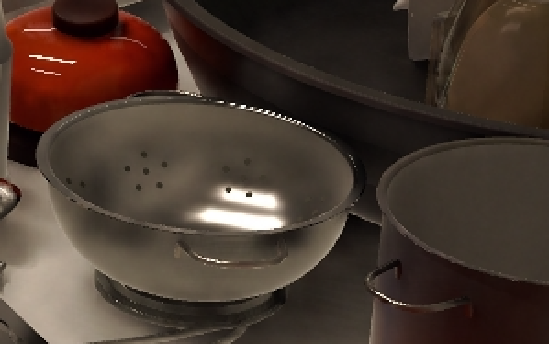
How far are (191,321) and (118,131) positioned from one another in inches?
3.00

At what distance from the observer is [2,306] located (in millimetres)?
854

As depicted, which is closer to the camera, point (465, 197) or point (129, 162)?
point (465, 197)

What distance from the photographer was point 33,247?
91.3cm

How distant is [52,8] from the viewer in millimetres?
975

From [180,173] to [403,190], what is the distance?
115 mm

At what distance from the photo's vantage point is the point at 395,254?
79.5 centimetres

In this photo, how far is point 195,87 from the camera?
40.95 inches

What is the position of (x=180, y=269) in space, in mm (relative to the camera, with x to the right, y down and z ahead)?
(-27, 28, 845)

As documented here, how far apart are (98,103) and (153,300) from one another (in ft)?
0.343

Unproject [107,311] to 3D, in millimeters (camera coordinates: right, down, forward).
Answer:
(-50, 41, 878)

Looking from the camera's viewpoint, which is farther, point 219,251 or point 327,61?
point 327,61

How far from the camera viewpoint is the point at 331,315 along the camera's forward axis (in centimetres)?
88.9

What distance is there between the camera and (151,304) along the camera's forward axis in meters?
0.874

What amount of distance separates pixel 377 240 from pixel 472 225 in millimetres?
88

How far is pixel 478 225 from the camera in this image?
0.856 meters

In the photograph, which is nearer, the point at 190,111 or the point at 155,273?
the point at 155,273
